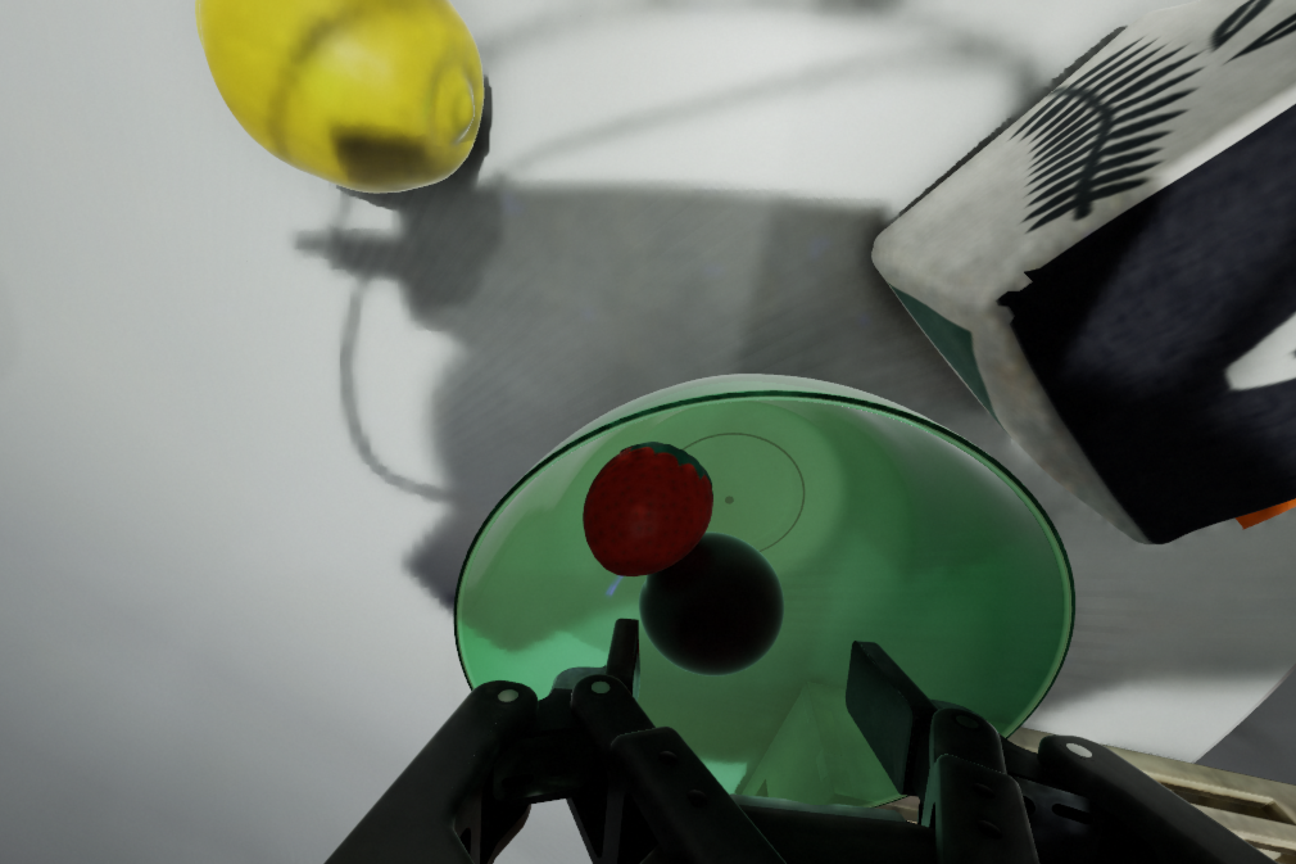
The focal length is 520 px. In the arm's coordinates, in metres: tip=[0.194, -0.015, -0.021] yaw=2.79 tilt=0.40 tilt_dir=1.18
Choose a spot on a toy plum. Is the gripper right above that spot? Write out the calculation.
Toy plum: pixel (734, 588)
Spot straight below the gripper: (735, 630)
Offset right in the image ≈ 0.000 m
Offset up in the image ≈ 0.009 m
Image right, in the arm's axes = (cos(yaw), sin(yaw)) = (cos(2.79), sin(2.79)) = (-0.939, 0.344)
Image up, in the arm's axes = (-sin(yaw), cos(yaw)) = (-0.344, -0.939)
Move = offset right * image right + offset up * image up = 0.000 * (-0.939, 0.344) + 0.009 * (-0.344, -0.939) = (-0.003, -0.008) m
New position = tip + move = (0.194, -0.015) + (-0.003, -0.008) = (0.191, -0.023) m
Distance to move = sqrt((-0.003)^2 + (-0.008)^2) = 0.009 m
Lined up (within 0.02 m)? 0.009 < 0.02, so yes
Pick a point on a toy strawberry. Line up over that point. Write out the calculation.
Toy strawberry: pixel (665, 500)
Spot straight below the gripper: (735, 630)
Offset right in the image ≈ -0.027 m
Offset up in the image ≈ 0.039 m
Image right, in the arm's axes = (cos(yaw), sin(yaw)) = (cos(2.79), sin(2.79)) = (-0.939, 0.344)
Image up, in the arm's axes = (-sin(yaw), cos(yaw)) = (-0.344, -0.939)
Move = offset right * image right + offset up * image up = -0.027 * (-0.939, 0.344) + 0.039 * (-0.344, -0.939) = (0.012, -0.046) m
New position = tip + move = (0.194, -0.015) + (0.012, -0.046) = (0.206, -0.061) m
Distance to move = sqrt(0.012^2 + (-0.046)^2) = 0.048 m
Lined up to begin with (within 0.02 m)? 0.048 >= 0.02, so no
